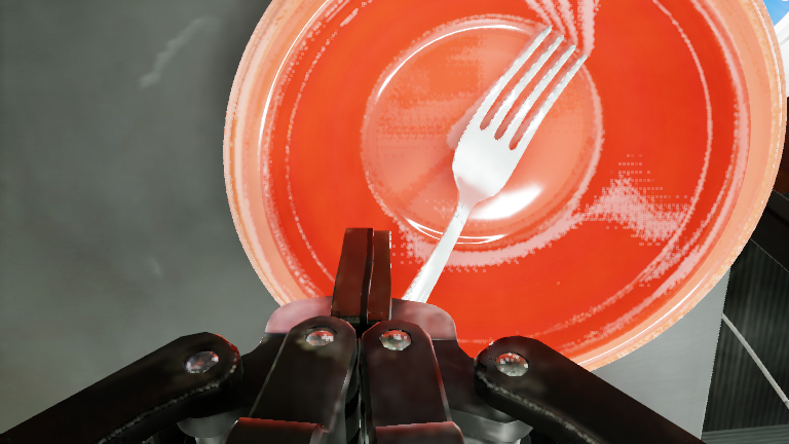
[request] How far ahead of your fingertips is the metal utensil, counting only the way the gripper faces? (in centimeters) Number only.
[reply] 7.7
[request] Does the direction the gripper faces take it within 2 cm of the metal utensil?
[reply] No
[request] Gripper-frame vertical error to the spot at (126, 310)? (in centimeters)
[reply] down 8.6
[request] Fingertip proximity: the spot at (47, 208) or the spot at (565, 234)?
[reply] spot at (565, 234)
[request] teleop check: sideways distance from claw to the spot at (126, 310)? (in centimeters)
[reply] left 12.1
[request] If the hand keeps moving straight where it points, how far until the fingertips are level with the spot at (126, 310)? (in centimeters) Number only.
[reply] 9.6
